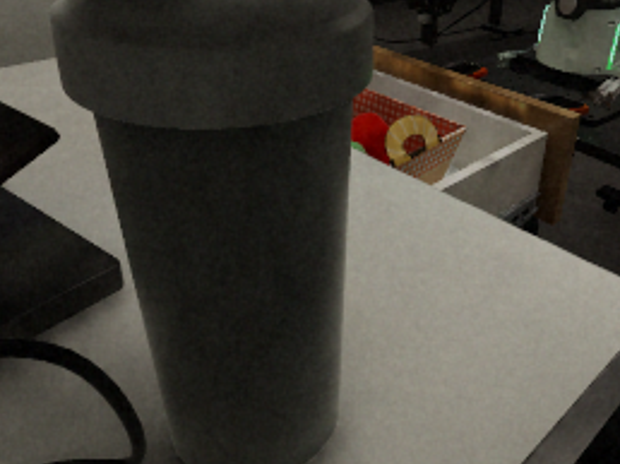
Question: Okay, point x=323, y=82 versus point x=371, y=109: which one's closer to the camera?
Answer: point x=323, y=82

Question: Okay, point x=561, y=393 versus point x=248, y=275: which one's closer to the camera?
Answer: point x=248, y=275

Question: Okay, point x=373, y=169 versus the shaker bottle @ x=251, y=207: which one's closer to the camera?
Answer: shaker bottle @ x=251, y=207

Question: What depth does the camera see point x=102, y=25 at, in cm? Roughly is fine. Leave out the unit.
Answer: 17

